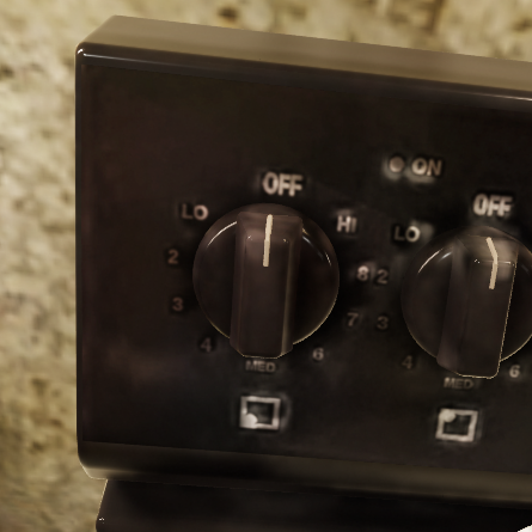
The true width of the range knob at (458, 294) is 50 mm.
From the viewpoint of this photo, the range knob at (458, 294) is 305 mm away.
